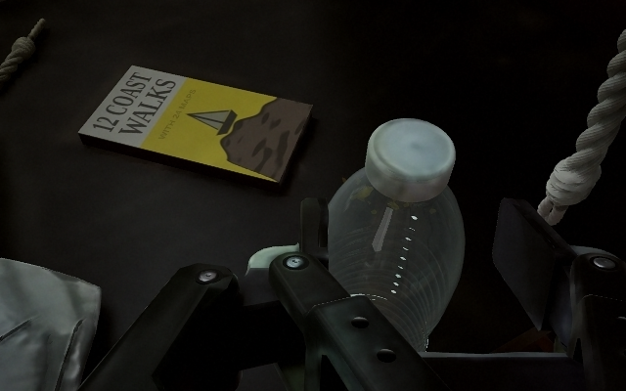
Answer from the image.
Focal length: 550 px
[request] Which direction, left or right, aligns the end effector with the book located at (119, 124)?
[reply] left
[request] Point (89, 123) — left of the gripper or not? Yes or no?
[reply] yes
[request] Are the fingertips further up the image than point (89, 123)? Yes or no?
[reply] no
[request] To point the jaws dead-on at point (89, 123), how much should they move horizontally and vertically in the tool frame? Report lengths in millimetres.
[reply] left: 211 mm, down: 46 mm
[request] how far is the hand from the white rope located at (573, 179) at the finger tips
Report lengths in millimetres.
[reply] 100 mm
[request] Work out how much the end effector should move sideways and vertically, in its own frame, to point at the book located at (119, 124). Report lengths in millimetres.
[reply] left: 186 mm, down: 47 mm
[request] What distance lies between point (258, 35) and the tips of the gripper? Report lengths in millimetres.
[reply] 431 mm
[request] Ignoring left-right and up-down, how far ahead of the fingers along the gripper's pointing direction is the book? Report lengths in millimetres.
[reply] 288 mm
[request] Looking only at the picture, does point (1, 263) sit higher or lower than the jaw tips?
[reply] lower
